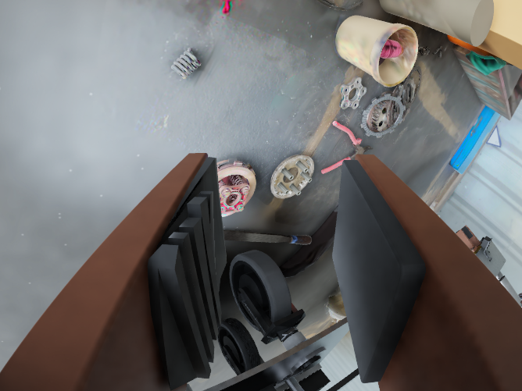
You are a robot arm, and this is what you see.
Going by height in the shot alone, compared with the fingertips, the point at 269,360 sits lower.
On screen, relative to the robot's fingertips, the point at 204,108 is higher.
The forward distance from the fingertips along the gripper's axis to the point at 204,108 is 15.0 in.
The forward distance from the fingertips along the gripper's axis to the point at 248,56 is 15.7 in.
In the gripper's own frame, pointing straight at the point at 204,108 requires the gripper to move down.
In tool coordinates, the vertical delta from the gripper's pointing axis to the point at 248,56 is 1.2 in up.
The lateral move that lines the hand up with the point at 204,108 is 4.2 in left.
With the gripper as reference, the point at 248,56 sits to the left.
